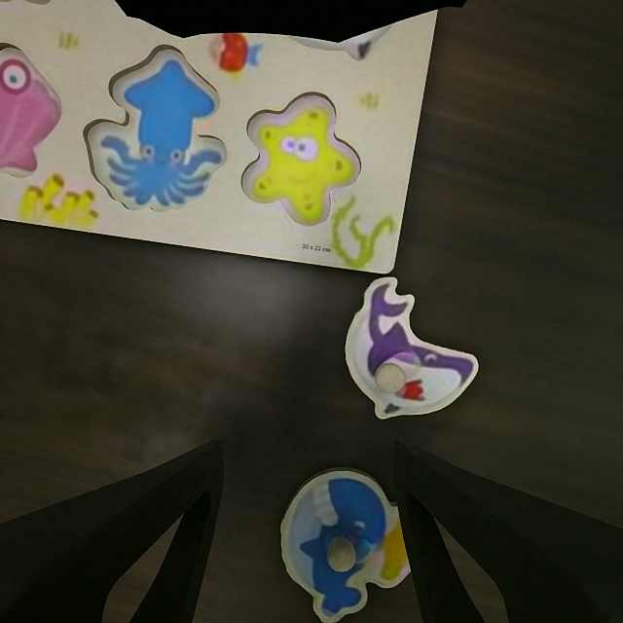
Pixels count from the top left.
how far do I still have to push forward to be even with the spot at pixel [430, 27]
about 7.5 cm

how far forward along the approach axis is the spot at pixel [364, 114] relative to the finger tips
about 7.0 cm

In this image, how far are the gripper's fingertips from the spot at pixel [264, 323]?
about 7.3 cm

How much do the fingers need to go left or right to get in line with the spot at pixel [430, 27]?
right 4.8 cm

